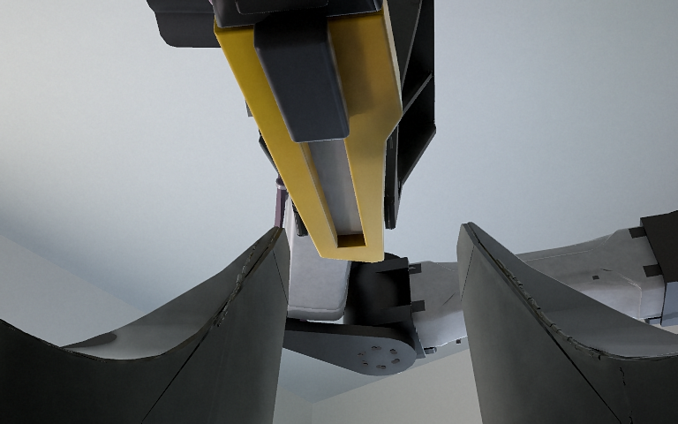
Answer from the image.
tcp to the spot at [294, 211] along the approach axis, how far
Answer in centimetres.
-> 2.9cm
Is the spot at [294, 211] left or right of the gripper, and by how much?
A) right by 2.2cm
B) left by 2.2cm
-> B
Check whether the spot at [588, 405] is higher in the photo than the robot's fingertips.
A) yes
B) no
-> B
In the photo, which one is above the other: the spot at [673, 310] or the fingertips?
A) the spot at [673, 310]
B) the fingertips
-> B
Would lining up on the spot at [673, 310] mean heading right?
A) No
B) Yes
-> B
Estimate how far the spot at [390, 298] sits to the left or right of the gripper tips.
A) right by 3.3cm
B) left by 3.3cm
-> A
